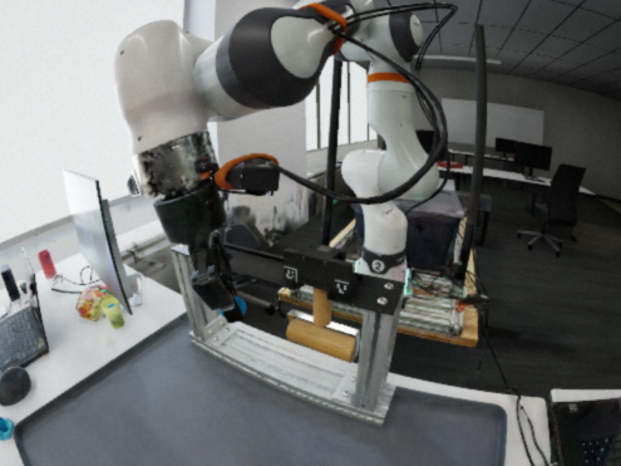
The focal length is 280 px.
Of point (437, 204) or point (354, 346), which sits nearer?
point (354, 346)

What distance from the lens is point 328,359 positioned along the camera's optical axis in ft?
1.94

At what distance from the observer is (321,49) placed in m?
0.24

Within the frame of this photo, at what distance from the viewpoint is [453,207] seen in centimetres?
89.8

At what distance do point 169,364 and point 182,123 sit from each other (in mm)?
559

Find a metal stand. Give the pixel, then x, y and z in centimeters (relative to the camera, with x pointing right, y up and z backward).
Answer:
(297,381), at (-2.4, -28.3, -48.8)

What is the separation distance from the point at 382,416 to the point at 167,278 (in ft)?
5.69

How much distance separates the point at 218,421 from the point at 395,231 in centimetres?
56.8

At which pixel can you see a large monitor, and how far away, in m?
[89,202], 0.515 m

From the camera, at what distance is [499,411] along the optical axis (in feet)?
1.24

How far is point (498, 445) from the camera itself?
31.9cm

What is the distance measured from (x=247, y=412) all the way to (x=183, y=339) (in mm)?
285

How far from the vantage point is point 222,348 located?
1.859 feet

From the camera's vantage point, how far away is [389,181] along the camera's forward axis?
23.85 inches

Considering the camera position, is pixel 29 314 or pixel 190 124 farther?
pixel 29 314

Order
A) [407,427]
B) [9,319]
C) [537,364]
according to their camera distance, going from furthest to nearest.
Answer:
[537,364], [9,319], [407,427]

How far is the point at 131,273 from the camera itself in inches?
37.28

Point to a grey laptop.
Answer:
(31, 343)

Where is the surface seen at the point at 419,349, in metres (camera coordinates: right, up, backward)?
(0.628, -0.676, -1.447)

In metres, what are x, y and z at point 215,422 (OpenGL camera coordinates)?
(-0.177, -0.354, -0.422)
